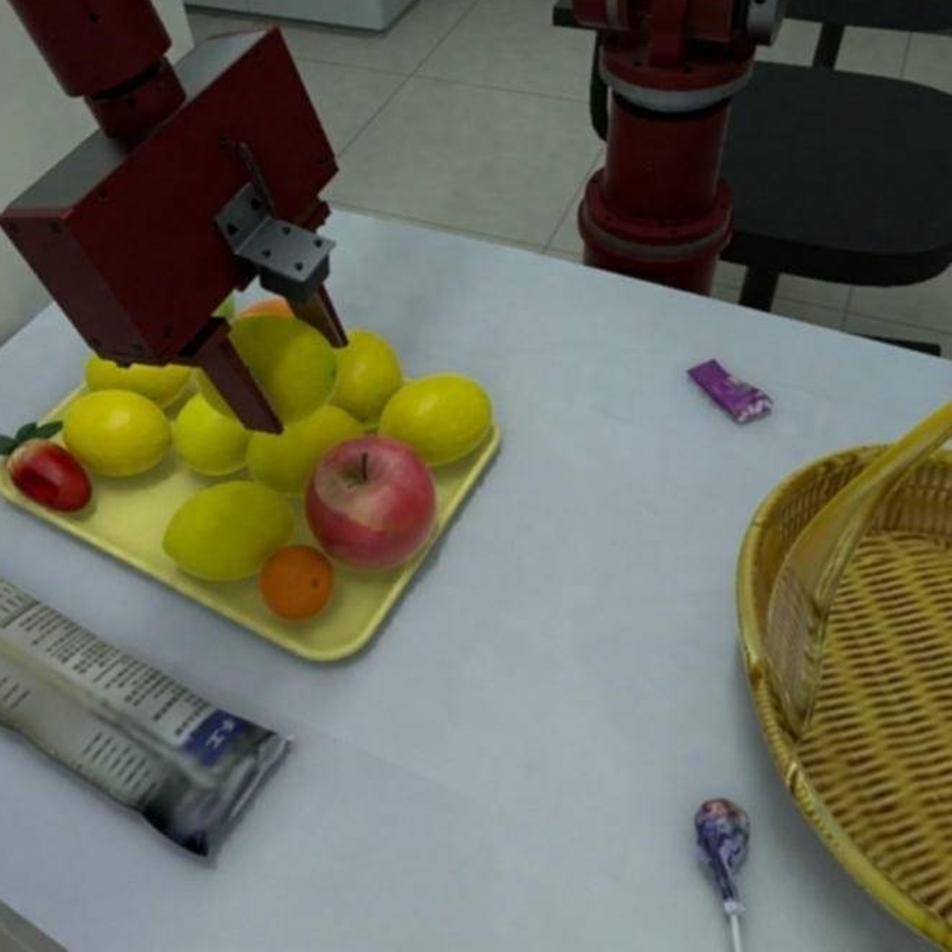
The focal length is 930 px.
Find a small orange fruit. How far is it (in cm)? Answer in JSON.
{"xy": [307, 583], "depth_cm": 53.5}
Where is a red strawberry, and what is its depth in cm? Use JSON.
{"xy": [45, 464], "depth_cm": 61.6}
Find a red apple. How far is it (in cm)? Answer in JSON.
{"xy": [380, 517], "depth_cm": 53.4}
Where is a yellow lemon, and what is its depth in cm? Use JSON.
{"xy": [115, 438], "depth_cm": 61.4}
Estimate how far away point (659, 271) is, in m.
0.857
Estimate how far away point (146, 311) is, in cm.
36.2
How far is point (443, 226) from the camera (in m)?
2.059
